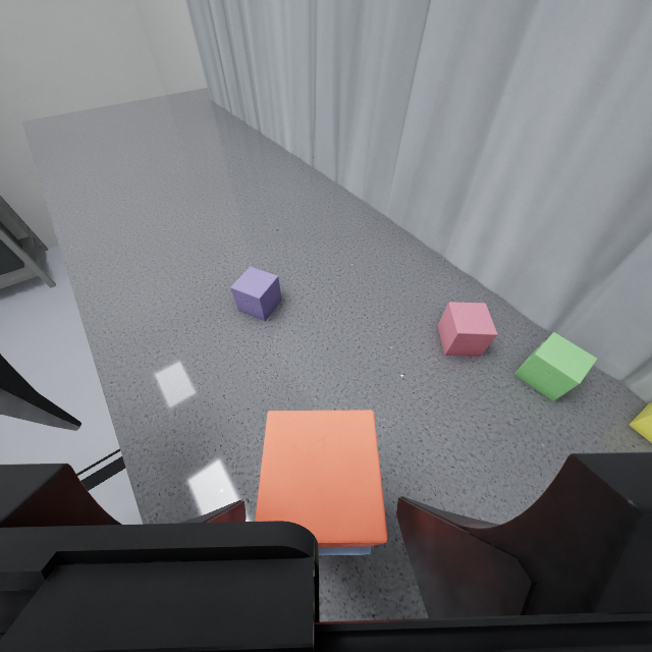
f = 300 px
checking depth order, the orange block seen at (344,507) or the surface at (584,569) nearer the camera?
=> surface at (584,569)
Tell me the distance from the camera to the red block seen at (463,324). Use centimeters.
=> 39.6
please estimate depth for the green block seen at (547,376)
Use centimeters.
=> 37.5
